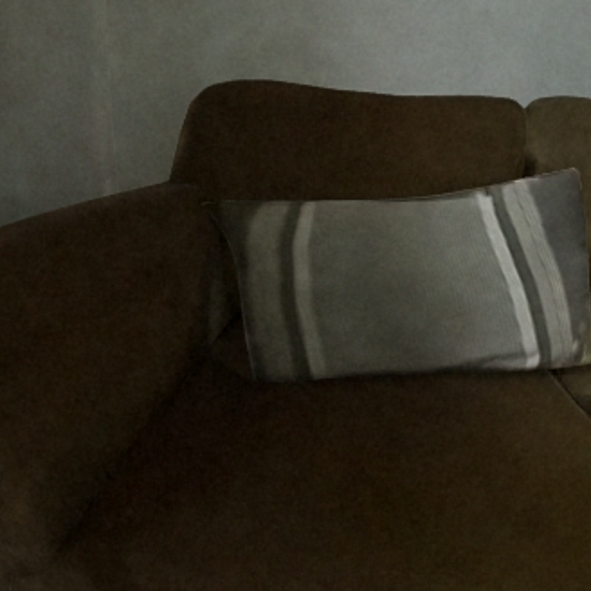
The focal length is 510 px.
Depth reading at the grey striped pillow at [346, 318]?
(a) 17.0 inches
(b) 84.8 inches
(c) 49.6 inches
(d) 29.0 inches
d
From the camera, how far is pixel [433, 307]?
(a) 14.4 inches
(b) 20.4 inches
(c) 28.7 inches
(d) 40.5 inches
c
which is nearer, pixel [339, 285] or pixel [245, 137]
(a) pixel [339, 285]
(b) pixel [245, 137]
a
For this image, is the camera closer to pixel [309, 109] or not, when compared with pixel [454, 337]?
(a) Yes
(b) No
b
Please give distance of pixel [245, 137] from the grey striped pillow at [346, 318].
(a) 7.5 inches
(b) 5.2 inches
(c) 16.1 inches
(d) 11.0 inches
c
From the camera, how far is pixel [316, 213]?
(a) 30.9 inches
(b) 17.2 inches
a
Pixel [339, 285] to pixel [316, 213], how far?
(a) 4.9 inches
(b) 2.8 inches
a
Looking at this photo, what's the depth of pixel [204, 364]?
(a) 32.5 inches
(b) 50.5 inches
a
